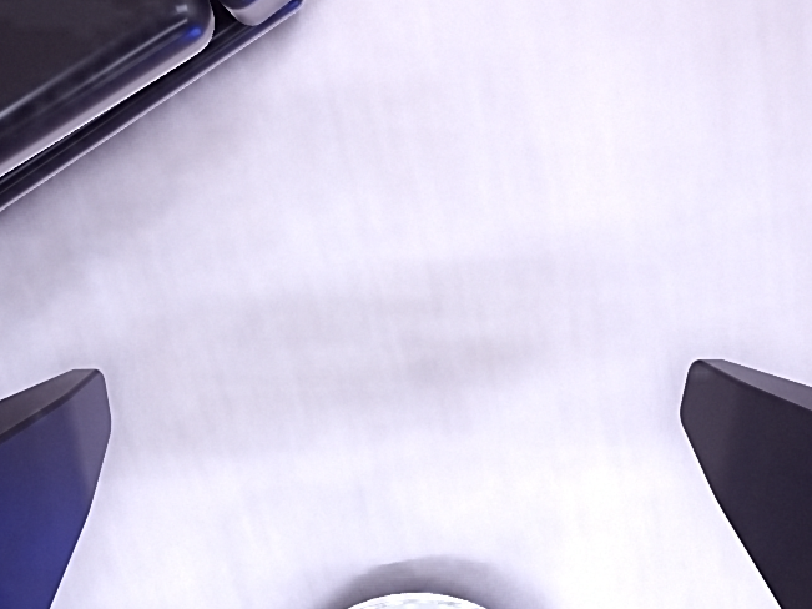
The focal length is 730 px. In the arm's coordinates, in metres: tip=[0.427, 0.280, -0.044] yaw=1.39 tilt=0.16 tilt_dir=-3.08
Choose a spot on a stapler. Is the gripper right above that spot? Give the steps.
Stapler: at (39, 24)
Where the gripper would land: (390, 349)
Offset right in the image ≈ -0.047 m
Offset up in the image ≈ 0.053 m
Image right, in the arm's axes = (cos(yaw), sin(yaw)) = (cos(1.39), sin(1.39)) = (0.180, 0.984)
Image up, in the arm's axes = (-sin(yaw), cos(yaw)) = (-0.984, 0.180)
Move = offset right · image right + offset up · image up = -0.047 · (0.180, 0.984) + 0.053 · (-0.984, 0.180) = (-0.061, -0.037) m
Goal = tip + move = (0.427, 0.280) + (-0.061, -0.037) = (0.366, 0.243) m
Length of the move = √((-0.061)² + (-0.037)²) = 0.071 m
Lined up (within 0.02 m)? 0.071 ≥ 0.02, so no
